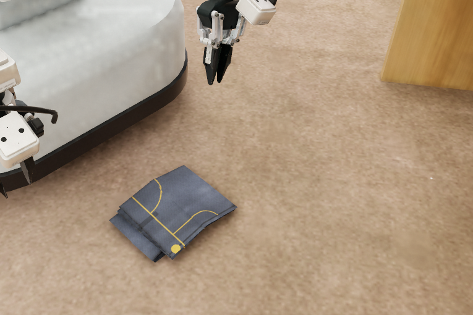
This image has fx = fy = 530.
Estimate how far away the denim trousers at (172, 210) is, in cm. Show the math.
True size ≈ 18.5 cm
Edge pixels: (133, 243), (207, 182)
Apparent size = √((207 − 133)² + (243 − 182)²) = 96 px
Distance = focal length × true size ÷ apparent size = 530 × 18.5 ÷ 96 = 102.1 cm
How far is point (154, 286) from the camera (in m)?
0.882
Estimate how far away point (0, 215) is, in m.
0.989
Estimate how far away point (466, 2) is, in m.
1.089
